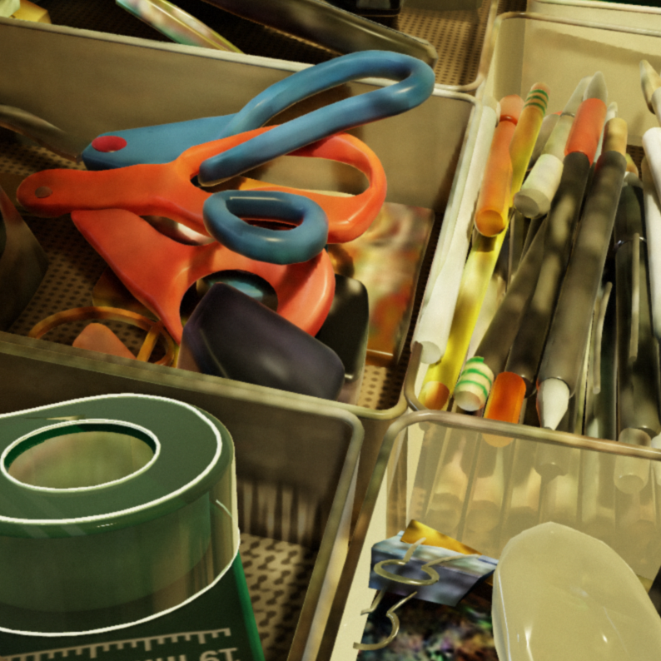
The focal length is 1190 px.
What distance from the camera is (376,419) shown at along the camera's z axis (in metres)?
0.27

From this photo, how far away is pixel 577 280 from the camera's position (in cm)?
31.2

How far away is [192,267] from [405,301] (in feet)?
0.22

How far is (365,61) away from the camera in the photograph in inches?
14.37

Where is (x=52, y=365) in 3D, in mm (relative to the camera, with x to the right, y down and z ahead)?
(-64, 8, 274)

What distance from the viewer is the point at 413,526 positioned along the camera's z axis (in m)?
0.27

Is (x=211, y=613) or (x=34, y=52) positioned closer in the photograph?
(x=211, y=613)

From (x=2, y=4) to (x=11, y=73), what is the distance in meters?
0.07

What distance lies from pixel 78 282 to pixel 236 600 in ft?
0.53

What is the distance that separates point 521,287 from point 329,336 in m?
0.06

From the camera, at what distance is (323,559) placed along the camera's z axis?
0.754ft

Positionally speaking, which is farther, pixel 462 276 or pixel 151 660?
pixel 462 276

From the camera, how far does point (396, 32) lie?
0.45 m

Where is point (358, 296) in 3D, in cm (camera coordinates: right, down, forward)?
(0.8, -1.0, 33.9)

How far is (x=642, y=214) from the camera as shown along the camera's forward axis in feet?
1.19

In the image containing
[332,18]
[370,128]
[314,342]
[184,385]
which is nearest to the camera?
[184,385]

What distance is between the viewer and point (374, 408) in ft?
1.08
